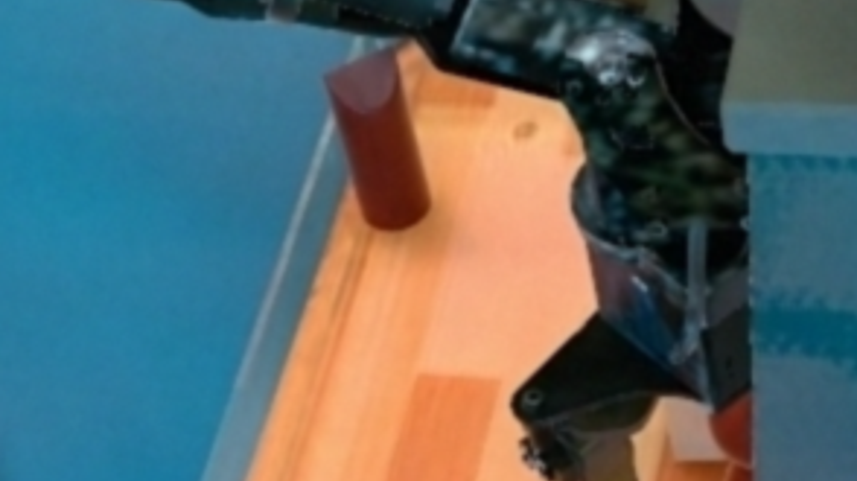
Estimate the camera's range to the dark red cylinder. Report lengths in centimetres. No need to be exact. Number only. 87
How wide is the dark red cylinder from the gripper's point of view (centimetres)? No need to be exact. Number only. 3
